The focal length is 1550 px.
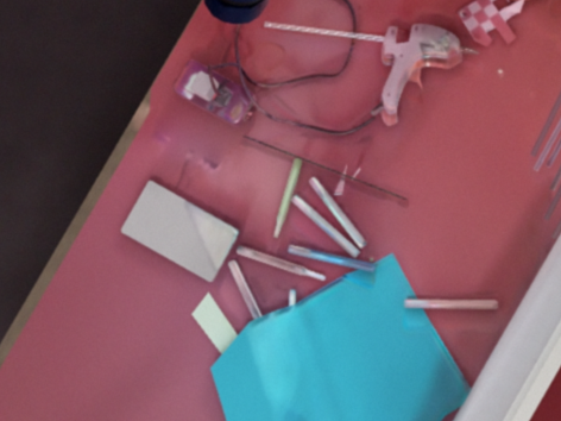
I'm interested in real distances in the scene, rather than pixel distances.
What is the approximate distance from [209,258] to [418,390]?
33.7cm

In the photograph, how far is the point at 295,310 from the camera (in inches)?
83.33

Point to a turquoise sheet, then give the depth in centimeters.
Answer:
[370, 360], 211.9 centimeters

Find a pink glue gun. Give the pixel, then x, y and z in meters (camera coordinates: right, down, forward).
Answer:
(396, 44), at (0.159, -0.227, 2.123)

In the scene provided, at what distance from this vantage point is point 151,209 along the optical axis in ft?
7.025

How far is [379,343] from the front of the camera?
2120 millimetres

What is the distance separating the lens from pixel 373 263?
212.7 centimetres

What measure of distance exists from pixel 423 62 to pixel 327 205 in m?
0.235

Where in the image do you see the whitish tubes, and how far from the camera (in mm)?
(315, 182), 2130 mm

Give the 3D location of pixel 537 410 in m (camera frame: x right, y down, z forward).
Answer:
(0.347, 0.270, 2.102)

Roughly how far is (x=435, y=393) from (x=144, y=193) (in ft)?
1.584

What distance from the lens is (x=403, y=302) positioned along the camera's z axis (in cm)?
212.1

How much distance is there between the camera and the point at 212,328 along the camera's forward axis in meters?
2.137

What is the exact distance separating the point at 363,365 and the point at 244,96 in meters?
0.401

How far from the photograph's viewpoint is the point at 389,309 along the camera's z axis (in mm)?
2122

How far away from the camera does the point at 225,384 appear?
2114 millimetres

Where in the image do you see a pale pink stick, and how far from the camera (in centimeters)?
(413, 302), 210.8 centimeters

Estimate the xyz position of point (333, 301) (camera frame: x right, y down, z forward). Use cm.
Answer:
(7.2, 12.4, 212.3)
